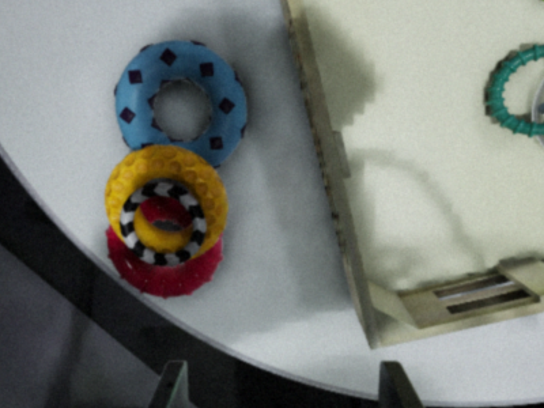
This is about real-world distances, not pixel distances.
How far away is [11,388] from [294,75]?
57.02 inches

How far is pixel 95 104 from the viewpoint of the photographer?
26.2cm

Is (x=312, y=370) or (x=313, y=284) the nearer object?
(x=313, y=284)

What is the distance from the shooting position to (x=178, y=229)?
28.9cm

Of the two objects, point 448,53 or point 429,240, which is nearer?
point 448,53

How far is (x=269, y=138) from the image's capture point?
0.267 m

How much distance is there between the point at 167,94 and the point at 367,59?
0.506 ft

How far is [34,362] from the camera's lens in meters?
1.253

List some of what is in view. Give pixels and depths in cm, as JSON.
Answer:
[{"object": "yellow ring", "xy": [151, 161], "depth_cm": 22.2}, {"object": "blue ring", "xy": [174, 55], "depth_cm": 22.4}]

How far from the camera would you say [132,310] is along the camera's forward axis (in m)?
1.541

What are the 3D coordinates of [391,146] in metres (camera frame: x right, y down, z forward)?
(0.093, -0.046, 0.263)

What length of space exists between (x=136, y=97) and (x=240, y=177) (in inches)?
3.80

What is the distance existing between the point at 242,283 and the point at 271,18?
0.217 meters

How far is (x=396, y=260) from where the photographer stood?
28.8 centimetres

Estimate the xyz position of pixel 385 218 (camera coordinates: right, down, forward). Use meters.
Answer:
(0.094, 0.011, 0.278)

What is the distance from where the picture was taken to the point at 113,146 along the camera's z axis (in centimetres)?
27.1

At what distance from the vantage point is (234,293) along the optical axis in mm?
304

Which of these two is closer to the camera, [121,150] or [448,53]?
[448,53]
